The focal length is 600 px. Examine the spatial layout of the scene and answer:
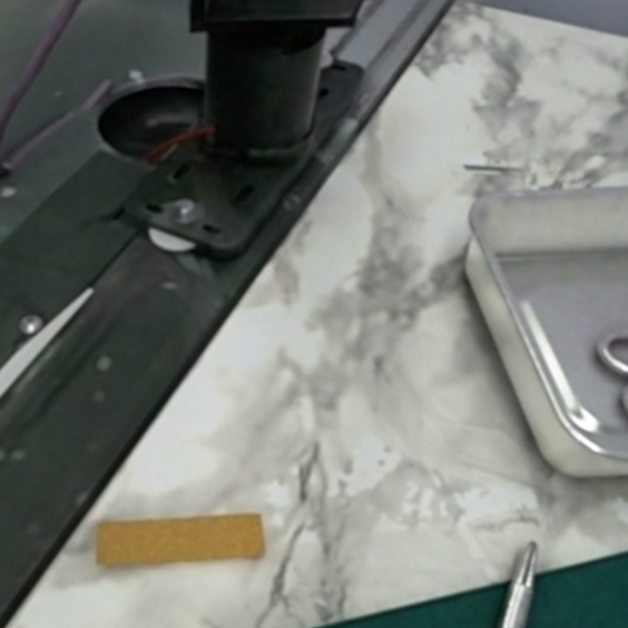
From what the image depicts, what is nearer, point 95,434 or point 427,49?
point 95,434

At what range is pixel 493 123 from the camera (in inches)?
17.79

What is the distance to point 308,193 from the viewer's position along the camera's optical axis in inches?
15.14

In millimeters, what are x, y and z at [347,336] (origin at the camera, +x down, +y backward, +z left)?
(14, -309, -13)

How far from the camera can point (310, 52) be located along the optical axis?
34.7 centimetres

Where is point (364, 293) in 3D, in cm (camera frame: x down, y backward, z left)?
(-0.6, -33.1, -2.1)

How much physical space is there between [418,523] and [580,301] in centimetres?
15.5

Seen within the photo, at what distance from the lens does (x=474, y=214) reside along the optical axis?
329 mm

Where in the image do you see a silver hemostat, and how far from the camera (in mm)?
(520, 588), 225 mm

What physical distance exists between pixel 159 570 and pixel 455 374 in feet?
0.540

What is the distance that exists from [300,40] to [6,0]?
0.962 feet

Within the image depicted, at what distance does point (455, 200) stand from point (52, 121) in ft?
0.820

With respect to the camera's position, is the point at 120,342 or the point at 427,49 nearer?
the point at 120,342

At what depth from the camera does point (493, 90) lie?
478 millimetres

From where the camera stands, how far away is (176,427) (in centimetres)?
25.6

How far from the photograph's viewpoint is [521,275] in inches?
13.96

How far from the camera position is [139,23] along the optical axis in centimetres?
48.7
